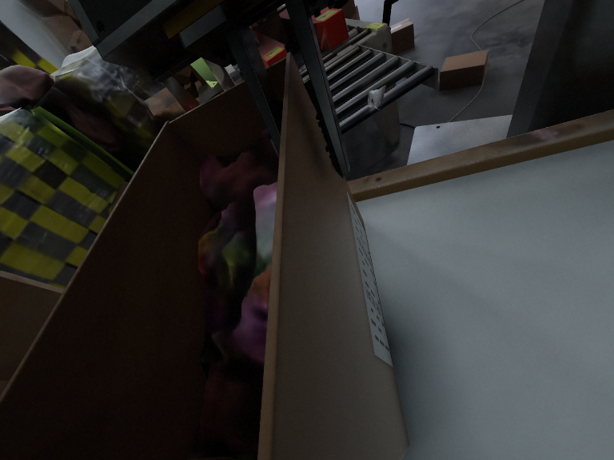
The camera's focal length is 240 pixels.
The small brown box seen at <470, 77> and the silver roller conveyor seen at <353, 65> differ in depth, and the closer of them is the silver roller conveyor.
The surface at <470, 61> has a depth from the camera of 1235 mm.
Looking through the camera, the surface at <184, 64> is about 144 mm away.
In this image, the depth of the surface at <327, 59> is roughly 829 mm.
